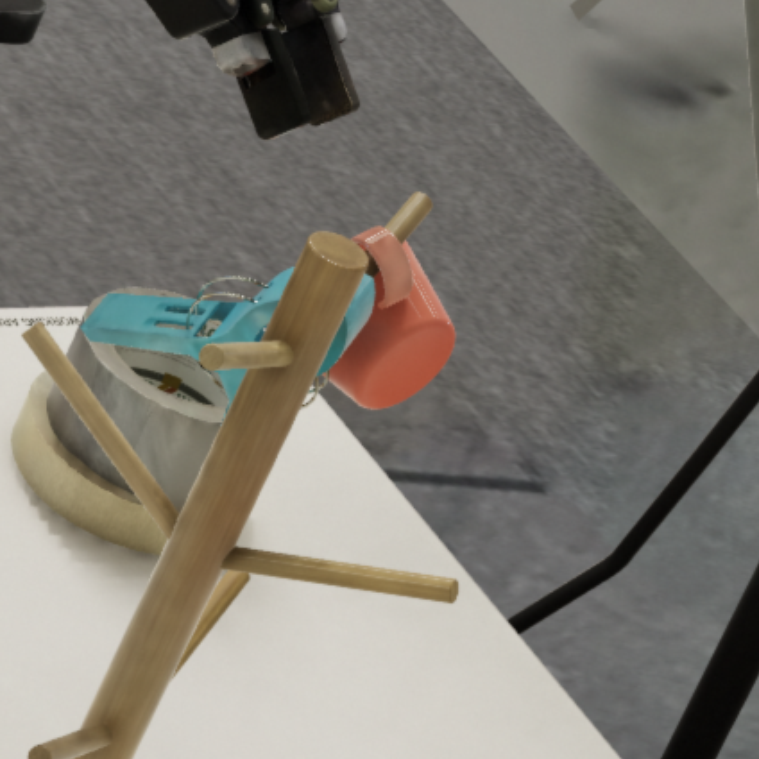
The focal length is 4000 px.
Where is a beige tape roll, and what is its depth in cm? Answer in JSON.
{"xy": [79, 500], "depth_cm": 180.4}
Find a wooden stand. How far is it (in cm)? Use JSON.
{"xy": [210, 534], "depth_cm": 141.9}
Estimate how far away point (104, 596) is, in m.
1.773
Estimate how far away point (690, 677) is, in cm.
332.3
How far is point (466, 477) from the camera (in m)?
3.450
